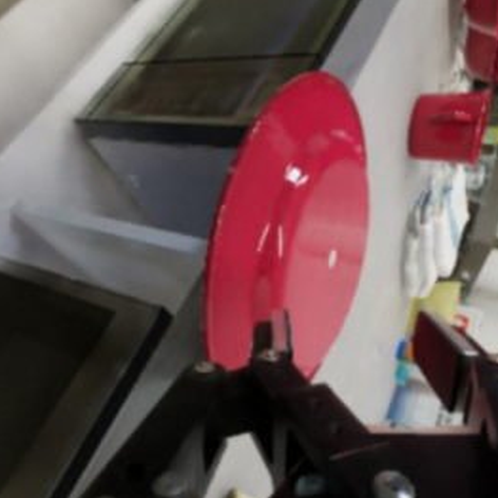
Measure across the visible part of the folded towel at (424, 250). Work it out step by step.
Actual size ≈ 19.0 cm
Endpoints: (422, 298), (429, 182)
Size in pixels = √((429 - 422)² + (298 - 182)²) = 116 px
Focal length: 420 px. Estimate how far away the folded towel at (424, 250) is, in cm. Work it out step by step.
Depth = focal length · actual size / size in pixels = 420 · 19.0 / 116 = 68.8 cm
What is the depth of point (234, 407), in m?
0.12
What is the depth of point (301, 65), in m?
0.45
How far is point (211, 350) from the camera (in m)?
0.23
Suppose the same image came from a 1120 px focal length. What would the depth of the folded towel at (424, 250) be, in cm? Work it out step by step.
Depth = focal length · actual size / size in pixels = 1120 · 19.0 / 116 = 183.4 cm
